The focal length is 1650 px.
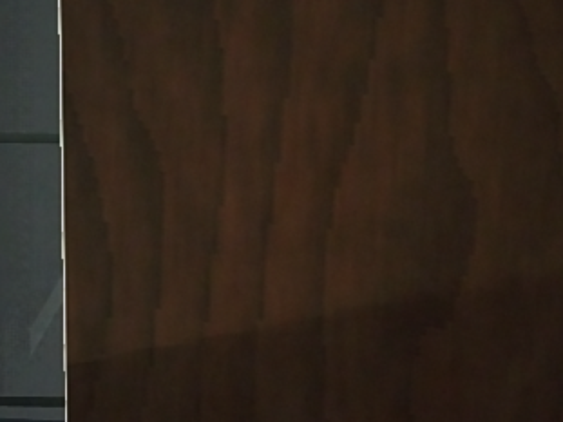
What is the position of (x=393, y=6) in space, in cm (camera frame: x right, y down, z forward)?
(0.8, -1.5, 12.2)

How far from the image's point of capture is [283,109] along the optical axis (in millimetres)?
124

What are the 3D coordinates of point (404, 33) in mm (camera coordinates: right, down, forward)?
(9, -13, 123)

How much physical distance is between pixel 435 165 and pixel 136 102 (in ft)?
0.07

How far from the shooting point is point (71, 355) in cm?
12.7

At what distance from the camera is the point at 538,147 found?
0.407ft

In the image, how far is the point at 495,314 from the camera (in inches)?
4.97

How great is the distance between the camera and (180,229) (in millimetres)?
125

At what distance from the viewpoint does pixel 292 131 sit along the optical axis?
124mm

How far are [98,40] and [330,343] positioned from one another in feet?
0.10

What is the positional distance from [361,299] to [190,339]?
1.3 centimetres

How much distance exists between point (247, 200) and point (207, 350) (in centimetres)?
1.2

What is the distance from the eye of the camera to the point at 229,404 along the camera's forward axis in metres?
0.13

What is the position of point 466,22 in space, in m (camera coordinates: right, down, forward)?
(0.014, -0.014, 0.122)

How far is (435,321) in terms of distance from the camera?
0.415ft

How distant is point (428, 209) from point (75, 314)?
2.8 centimetres

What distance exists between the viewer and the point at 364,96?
123 mm
